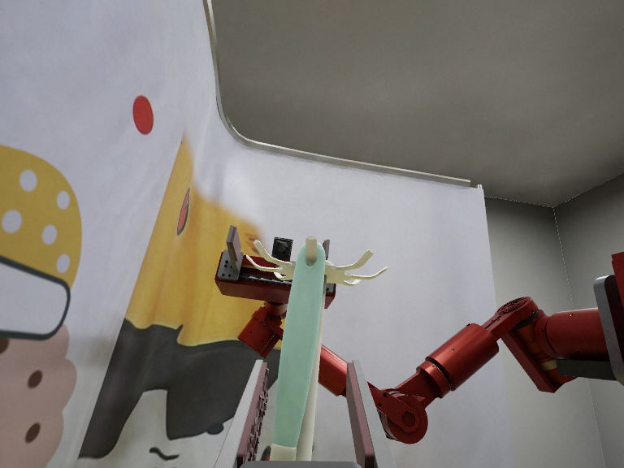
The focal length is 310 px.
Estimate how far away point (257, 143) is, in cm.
82.4
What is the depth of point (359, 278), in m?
0.219
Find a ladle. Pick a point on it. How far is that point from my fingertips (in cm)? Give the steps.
Where the fingertips would meet: at (307, 379), depth ≈ 15.5 cm
Ladle: at (290, 394), depth ≈ 16.6 cm
Forward = object depth - fingertip depth = 16.6 - 15.5 = 1.1 cm
Right of the fingertips ≈ -1.0 cm
Down from the fingertips ≈ 1.4 cm
Straight-line distance = √(forward² + right² + down²) = √(1.1² + (-1.0)² + 1.4²) = 2.0 cm
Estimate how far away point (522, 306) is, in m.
0.571
